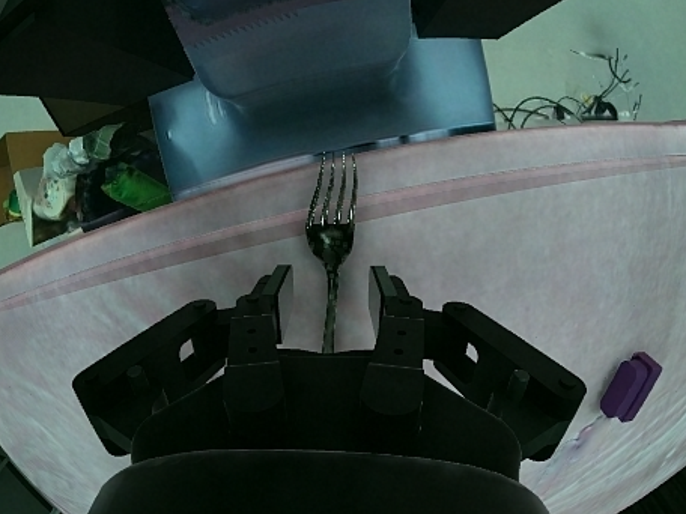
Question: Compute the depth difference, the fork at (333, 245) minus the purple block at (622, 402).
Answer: around -3.1 centimeters

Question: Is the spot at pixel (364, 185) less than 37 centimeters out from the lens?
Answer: yes

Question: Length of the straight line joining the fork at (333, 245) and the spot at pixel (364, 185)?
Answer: around 4.1 centimeters

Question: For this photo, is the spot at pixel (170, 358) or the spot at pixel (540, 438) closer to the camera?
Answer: the spot at pixel (540, 438)

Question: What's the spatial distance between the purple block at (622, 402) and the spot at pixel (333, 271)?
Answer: around 28.0 centimeters

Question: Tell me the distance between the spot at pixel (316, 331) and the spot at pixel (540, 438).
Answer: around 15.0 centimeters

